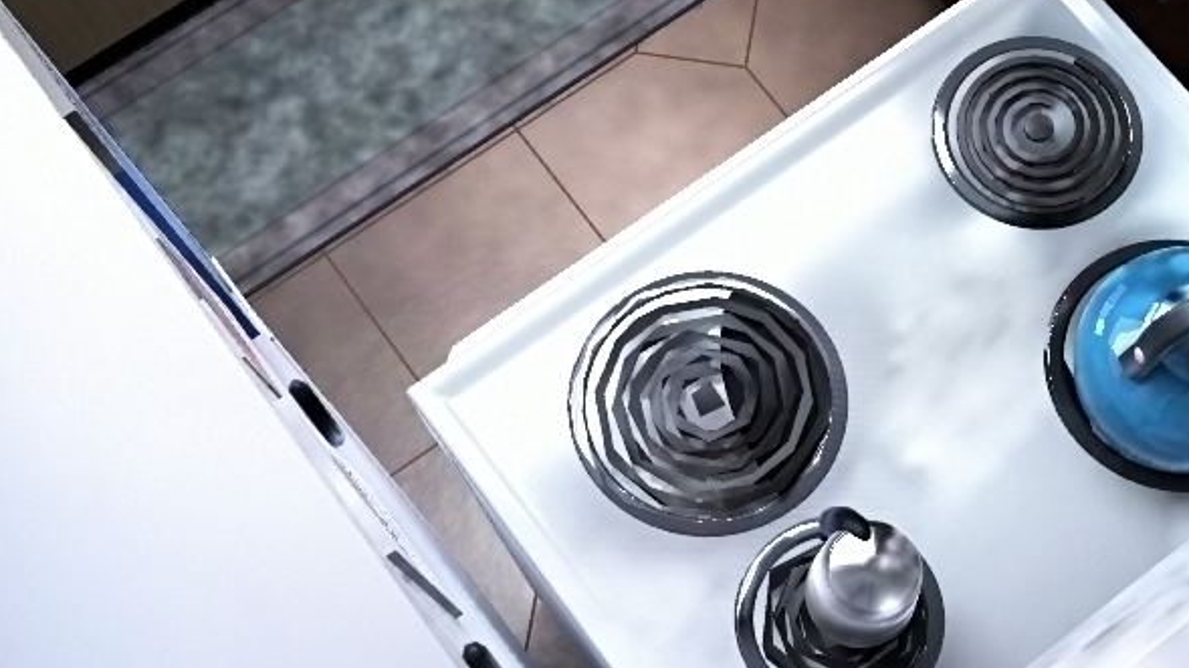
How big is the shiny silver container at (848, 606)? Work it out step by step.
True size ≈ 9.4 cm
Edges: (809, 568), (920, 591)
Apparent size = √((920 - 809)² + (591 - 568)²) = 113 px
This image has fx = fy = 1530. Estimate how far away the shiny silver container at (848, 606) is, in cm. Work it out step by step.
Depth = focal length · true size / apparent size = 1530 · 9.4 / 113 = 127.3 cm
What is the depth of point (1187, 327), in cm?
120.9
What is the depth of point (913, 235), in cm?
143.2
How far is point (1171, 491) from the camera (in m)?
1.37
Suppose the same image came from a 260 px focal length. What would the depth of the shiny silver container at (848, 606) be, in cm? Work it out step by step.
Depth = focal length · true size / apparent size = 260 · 9.4 / 113 = 21.6 cm
